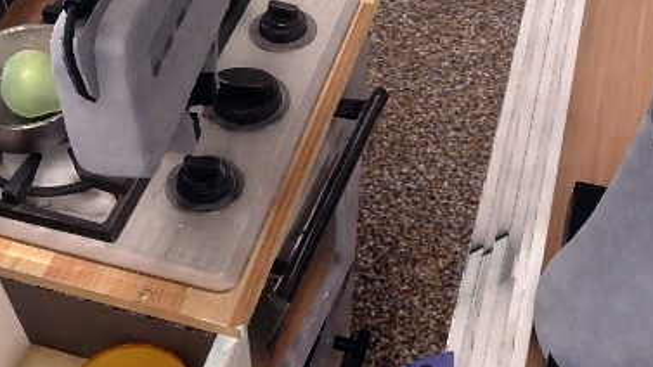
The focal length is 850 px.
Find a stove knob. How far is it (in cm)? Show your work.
Position in the image: (206, 182)
Opposite edges: (177, 180), (233, 180)
Apparent size = 233 - 177 = 56 px
Real size ~ 3.4 cm
Distance from the camera = focal length * real size / apparent size = 850 * 3.4 / 56 = 51.6 cm
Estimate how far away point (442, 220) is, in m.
1.20
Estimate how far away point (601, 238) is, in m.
0.38
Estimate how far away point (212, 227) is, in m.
0.51
